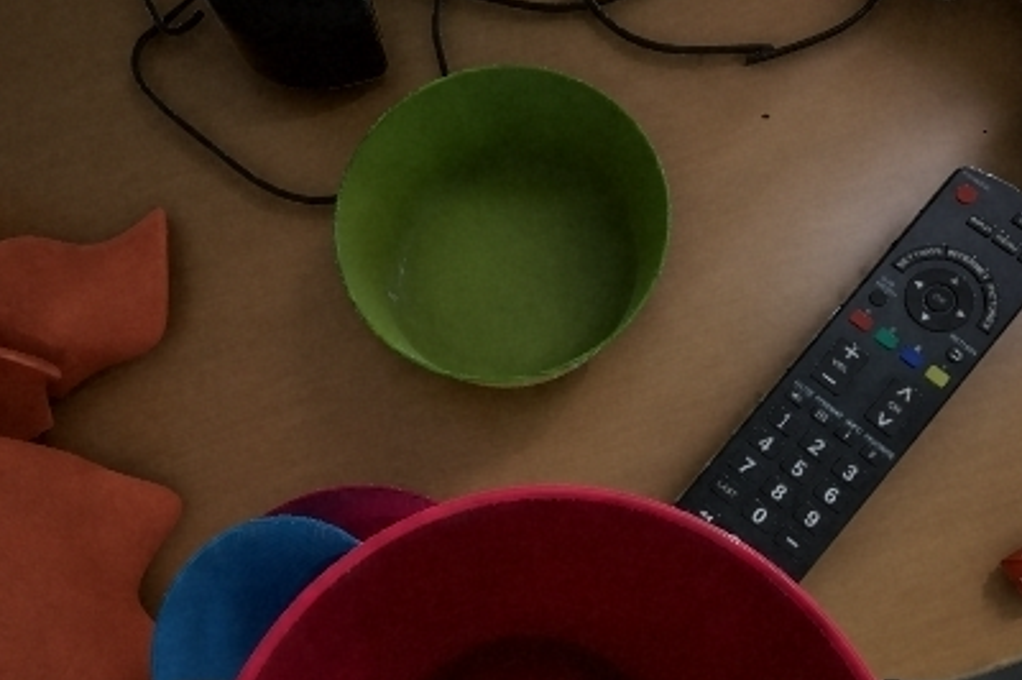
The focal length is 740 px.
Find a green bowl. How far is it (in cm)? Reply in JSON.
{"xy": [532, 218], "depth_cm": 30.6}
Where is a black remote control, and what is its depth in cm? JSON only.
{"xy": [908, 351], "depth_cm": 26.0}
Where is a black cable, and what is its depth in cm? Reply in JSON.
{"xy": [757, 57], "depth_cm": 30.8}
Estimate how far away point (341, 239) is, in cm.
26.4
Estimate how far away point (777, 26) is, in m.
0.31
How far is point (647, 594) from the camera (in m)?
0.11
